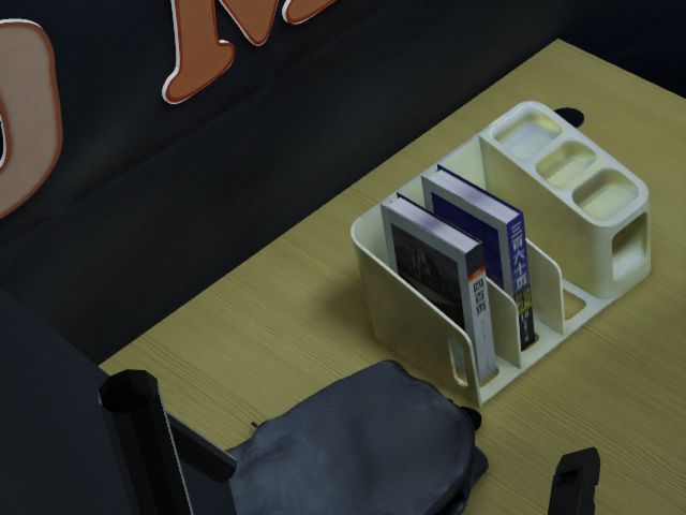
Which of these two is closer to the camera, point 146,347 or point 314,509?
point 314,509

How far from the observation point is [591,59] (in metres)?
3.283

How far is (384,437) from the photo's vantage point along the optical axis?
264.3 cm

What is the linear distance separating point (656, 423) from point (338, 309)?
0.505 meters

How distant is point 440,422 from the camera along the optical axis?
2.640 m

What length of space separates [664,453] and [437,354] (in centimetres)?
33.0

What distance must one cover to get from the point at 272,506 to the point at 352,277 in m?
0.480

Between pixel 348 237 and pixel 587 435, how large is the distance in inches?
21.37

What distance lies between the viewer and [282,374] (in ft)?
9.300

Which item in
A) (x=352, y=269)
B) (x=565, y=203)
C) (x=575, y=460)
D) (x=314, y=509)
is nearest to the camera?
(x=575, y=460)

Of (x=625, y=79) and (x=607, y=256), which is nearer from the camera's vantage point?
(x=607, y=256)

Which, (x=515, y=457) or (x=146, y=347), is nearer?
(x=515, y=457)

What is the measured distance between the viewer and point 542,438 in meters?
2.683

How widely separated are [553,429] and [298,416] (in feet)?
1.109

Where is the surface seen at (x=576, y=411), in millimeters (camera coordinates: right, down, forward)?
(310, 205, 2711)

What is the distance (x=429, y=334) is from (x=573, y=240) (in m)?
0.261

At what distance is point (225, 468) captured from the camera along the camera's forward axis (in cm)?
93.1

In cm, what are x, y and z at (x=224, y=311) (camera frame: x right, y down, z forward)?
(-17.1, 7.8, 294.7)

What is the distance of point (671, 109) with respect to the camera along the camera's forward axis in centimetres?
316.0

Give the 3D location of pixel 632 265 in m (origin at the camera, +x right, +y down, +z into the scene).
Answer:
(0.408, 0.011, 2.865)

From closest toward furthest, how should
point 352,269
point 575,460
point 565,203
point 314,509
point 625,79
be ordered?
point 575,460, point 314,509, point 565,203, point 352,269, point 625,79

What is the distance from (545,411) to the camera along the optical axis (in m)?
2.718

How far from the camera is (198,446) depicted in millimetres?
875
